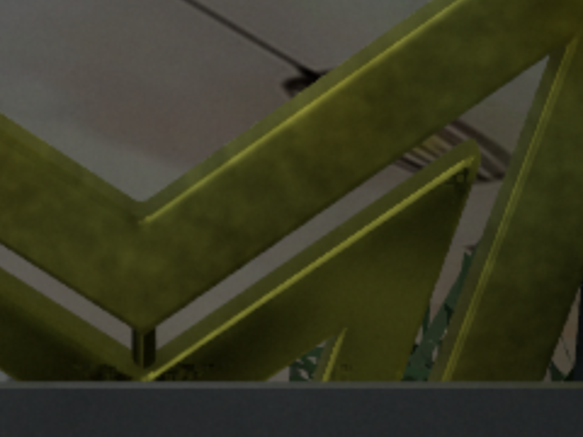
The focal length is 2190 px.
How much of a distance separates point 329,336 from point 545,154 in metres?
0.023

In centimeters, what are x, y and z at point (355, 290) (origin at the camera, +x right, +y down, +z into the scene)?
(0.5, 0.6, 17.6)

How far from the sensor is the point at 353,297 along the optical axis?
0.176 m

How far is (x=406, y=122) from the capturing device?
0.171 metres

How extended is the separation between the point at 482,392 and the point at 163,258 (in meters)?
0.117

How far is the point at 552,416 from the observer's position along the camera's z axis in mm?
57

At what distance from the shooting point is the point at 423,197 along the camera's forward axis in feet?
0.568

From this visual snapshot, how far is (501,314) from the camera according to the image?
0.580 ft

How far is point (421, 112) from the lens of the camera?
171 mm

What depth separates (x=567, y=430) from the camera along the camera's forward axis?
0.058 m

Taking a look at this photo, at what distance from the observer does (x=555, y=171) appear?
0.567ft

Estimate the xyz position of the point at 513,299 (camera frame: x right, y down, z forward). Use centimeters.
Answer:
(1.8, 0.6, 17.6)

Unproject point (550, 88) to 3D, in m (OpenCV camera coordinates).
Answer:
(0.020, -0.010, 0.171)

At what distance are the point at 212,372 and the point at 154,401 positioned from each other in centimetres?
12.1

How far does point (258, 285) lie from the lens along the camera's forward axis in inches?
7.01
